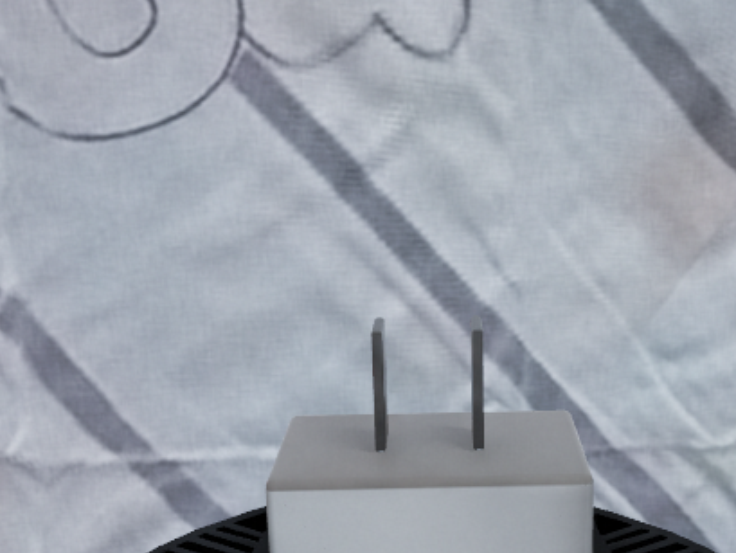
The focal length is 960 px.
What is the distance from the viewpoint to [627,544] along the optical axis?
11.4 cm

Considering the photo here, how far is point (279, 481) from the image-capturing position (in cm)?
10.9

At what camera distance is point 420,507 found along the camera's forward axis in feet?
0.354

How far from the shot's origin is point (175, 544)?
0.386 feet

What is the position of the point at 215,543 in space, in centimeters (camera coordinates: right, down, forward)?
(-1.8, 3.2, 11.7)

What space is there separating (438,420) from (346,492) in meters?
0.019

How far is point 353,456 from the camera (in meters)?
0.114

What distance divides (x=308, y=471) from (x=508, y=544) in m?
0.024

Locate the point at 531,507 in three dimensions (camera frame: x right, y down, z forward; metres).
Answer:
(0.018, 0.026, 0.107)

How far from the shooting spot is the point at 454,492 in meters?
0.107

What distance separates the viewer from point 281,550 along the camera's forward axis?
110 millimetres

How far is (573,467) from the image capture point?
0.355 feet

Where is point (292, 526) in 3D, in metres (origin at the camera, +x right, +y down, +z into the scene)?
(-0.008, 0.028, 0.110)

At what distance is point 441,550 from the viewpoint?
0.358 feet
